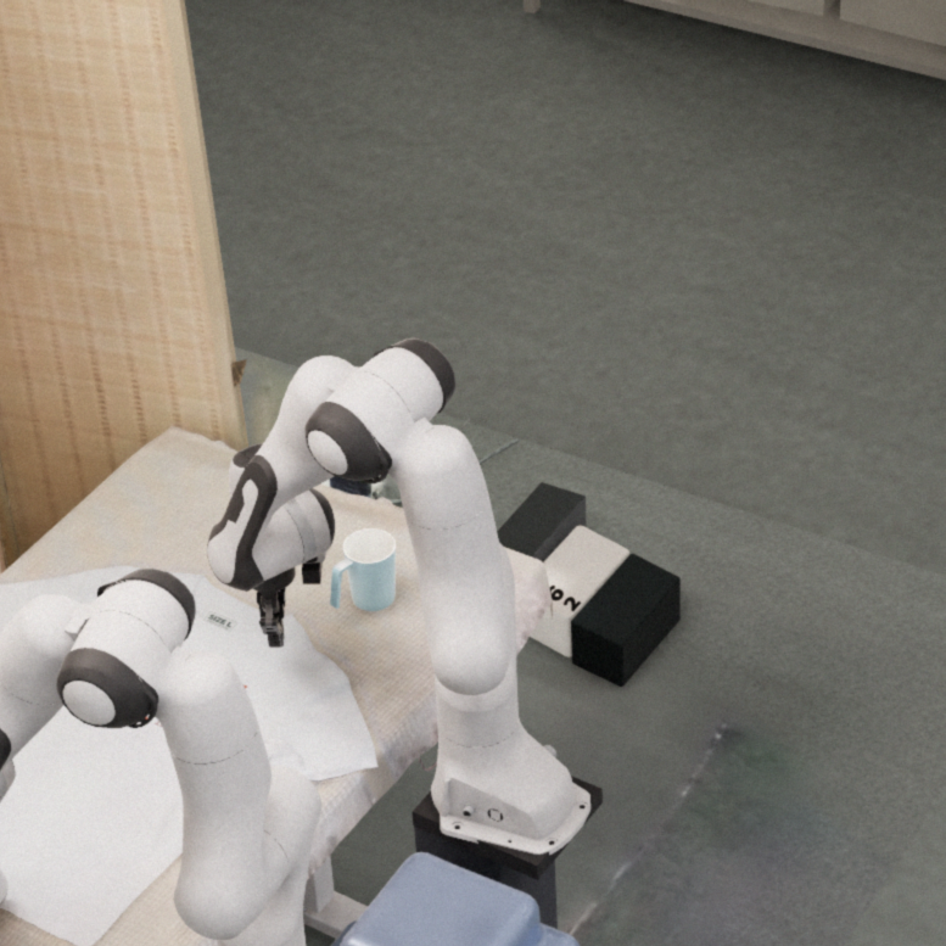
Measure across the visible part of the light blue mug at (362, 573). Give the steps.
Actual size ≈ 12.0 cm
Opposite edges: (362, 529), (362, 609)
Apparent size = 609 - 529 = 80 px
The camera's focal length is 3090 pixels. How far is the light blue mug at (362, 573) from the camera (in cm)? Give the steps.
Depth = focal length × actual size / apparent size = 3090 × 12.0 / 80 = 463.5 cm
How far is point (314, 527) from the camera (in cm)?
422.8
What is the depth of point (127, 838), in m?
4.30
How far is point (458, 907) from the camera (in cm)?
412.3
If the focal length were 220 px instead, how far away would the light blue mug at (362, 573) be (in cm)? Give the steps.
Depth = focal length × actual size / apparent size = 220 × 12.0 / 80 = 33.0 cm
